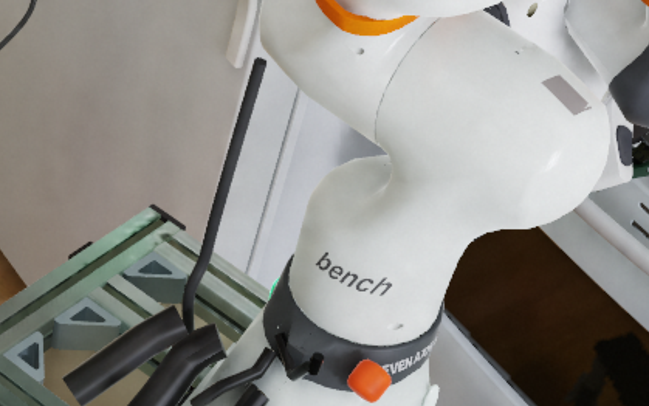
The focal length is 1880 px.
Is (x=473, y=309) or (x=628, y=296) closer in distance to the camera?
(x=628, y=296)

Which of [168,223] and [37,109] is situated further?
[37,109]

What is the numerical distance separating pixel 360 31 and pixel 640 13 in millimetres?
252

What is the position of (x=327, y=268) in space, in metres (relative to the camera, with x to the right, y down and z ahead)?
(0.002, 0.044, 1.273)

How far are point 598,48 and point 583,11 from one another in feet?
0.10

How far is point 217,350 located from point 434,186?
0.24 m

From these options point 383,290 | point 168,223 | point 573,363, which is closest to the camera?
point 383,290

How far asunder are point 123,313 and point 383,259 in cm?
31.1

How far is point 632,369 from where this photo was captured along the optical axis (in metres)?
1.81

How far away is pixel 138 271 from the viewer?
1.52m

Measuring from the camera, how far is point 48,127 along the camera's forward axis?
7.681 ft

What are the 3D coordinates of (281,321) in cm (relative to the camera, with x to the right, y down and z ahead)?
(-3.0, 8.3, 132.1)

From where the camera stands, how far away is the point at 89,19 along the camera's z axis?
2.19 metres

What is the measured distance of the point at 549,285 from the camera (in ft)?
6.16

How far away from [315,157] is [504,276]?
32.0 centimetres

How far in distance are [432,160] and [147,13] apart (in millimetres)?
962

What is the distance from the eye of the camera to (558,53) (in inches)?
53.26

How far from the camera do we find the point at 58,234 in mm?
2397

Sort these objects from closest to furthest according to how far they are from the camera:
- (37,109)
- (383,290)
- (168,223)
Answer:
(383,290), (168,223), (37,109)

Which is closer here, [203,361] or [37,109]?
[203,361]

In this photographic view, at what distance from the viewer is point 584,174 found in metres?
1.15

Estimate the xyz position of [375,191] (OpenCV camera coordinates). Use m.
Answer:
(0.034, -0.008, 1.252)

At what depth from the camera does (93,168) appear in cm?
227.3
